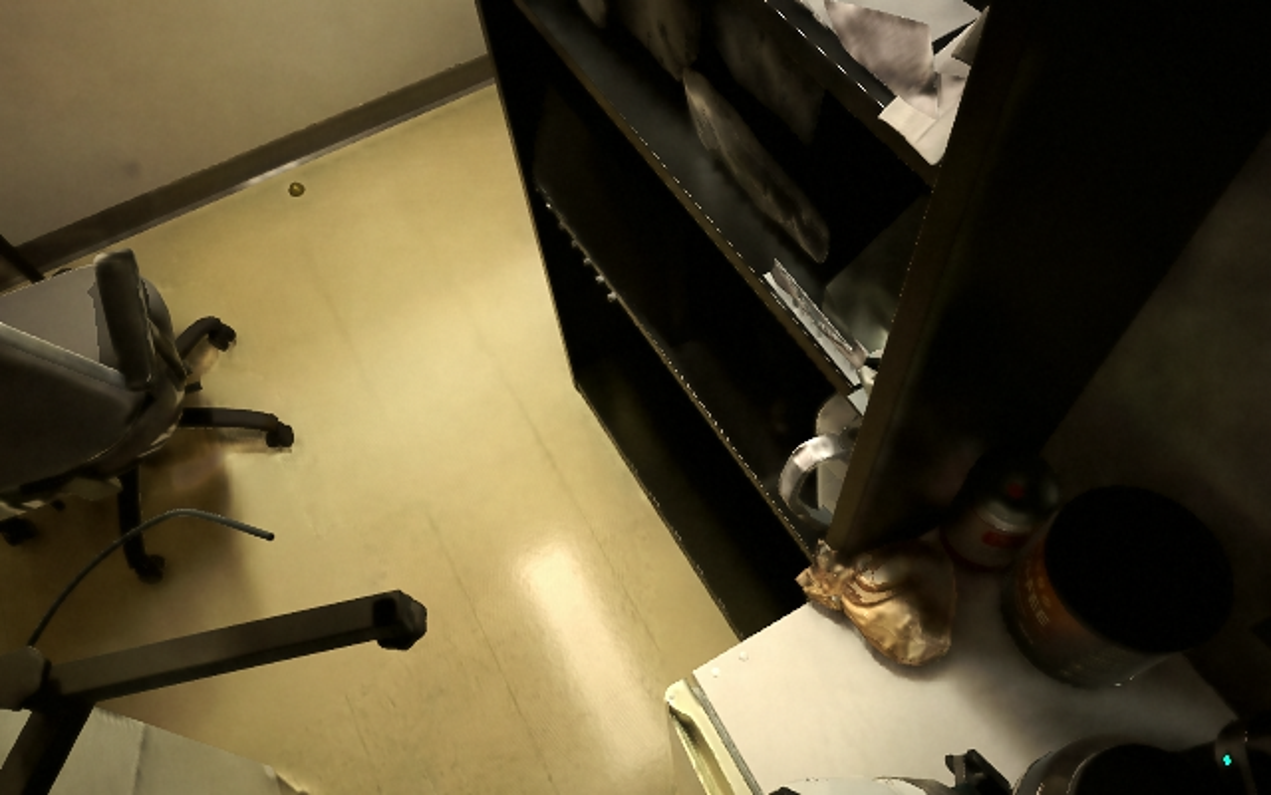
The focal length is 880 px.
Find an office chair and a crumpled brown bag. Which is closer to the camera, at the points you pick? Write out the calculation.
Office chair: pixel (98, 384), depth ≈ 136.2 cm
Crumpled brown bag: pixel (880, 581), depth ≈ 95.1 cm
Comparison: 95.1 < 136.2
Closer to the camera: crumpled brown bag
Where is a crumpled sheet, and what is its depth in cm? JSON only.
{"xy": [874, 48], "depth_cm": 56.1}
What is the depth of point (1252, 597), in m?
0.903
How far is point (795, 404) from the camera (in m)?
1.264
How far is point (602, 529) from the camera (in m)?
1.964
